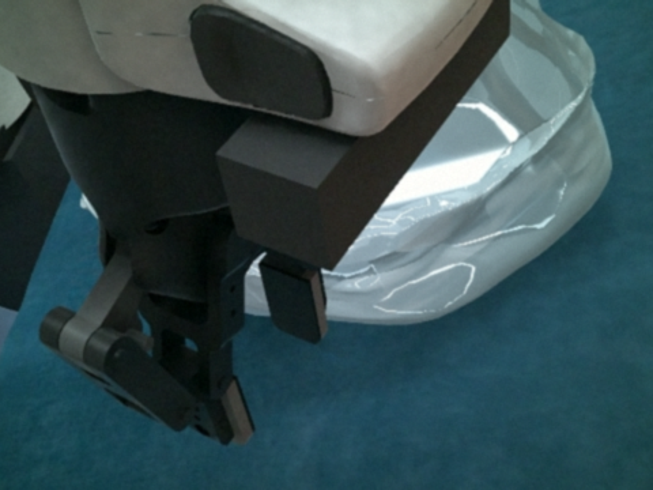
In this picture, how far from the camera is point x=219, y=321? A rough figure will do.
Answer:
31 centimetres
When you look at this picture and think about how far things are from the camera, which would you say is nearer, point x=197, y=388 or point x=229, y=479?
Answer:
Point x=197, y=388
Using depth, how far is point x=229, y=479 from point x=219, y=321? A rough figure will do.
Answer:
27 centimetres
is point x=147, y=97 closer than 50 centimetres to the camera
Answer:
Yes
Judging by depth only, is point x=260, y=229 nearer to the viewer than point x=272, y=279?
Answer:
Yes
From where this photo was taken, how far away is point x=203, y=252? A rough figure will do.
Answer:
30 centimetres
